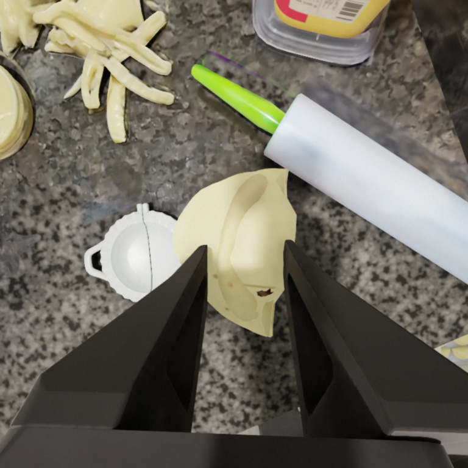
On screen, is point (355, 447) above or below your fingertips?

Point (355, 447) appears below the fingertips in the image.

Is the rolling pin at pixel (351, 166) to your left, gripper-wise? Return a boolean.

false

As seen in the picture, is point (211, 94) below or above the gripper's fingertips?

In the picture, point (211, 94) is above the gripper's fingertips.

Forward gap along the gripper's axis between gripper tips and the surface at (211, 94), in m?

0.146 metres forward.

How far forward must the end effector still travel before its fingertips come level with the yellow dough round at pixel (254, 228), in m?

About 0.005 metres, forward only.

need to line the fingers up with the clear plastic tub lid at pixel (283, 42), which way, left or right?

Confirmed: right.

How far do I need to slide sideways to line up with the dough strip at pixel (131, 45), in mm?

Just about 89 millimetres to the left.

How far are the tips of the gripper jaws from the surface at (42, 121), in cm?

Something like 21.1 centimetres.

